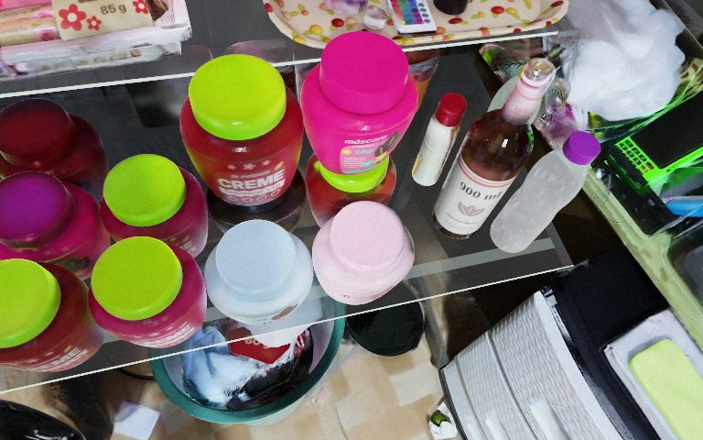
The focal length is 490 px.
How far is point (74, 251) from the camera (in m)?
0.566
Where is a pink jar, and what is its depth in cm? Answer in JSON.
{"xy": [345, 151], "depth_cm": 52.1}
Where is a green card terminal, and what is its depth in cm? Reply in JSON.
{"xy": [650, 149], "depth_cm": 71.8}
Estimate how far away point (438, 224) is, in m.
0.723
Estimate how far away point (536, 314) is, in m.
0.771
